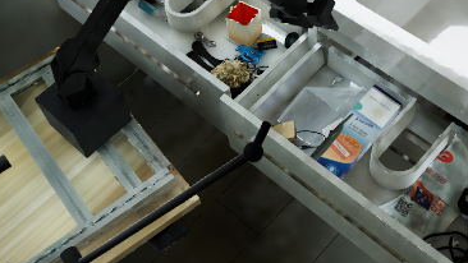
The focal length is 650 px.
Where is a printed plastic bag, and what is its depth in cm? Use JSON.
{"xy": [418, 202], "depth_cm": 147.0}
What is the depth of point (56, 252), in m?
1.354
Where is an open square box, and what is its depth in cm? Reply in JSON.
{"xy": [246, 32], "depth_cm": 176.3}
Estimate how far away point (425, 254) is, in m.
1.275
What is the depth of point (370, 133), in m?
1.570
